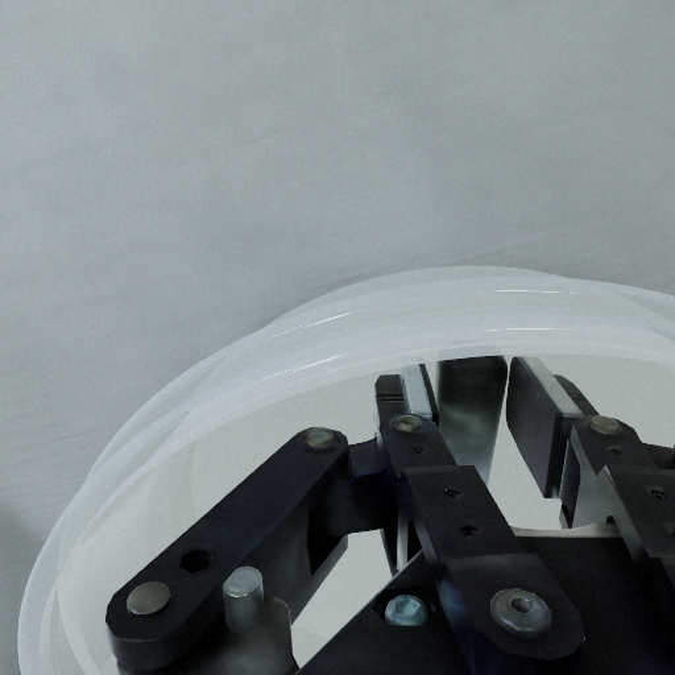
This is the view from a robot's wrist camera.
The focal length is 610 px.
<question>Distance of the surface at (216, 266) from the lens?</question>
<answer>196 millimetres</answer>
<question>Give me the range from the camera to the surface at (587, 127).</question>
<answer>171 millimetres</answer>
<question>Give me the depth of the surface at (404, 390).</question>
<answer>150 millimetres</answer>
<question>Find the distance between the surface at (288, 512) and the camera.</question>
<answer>100 millimetres</answer>
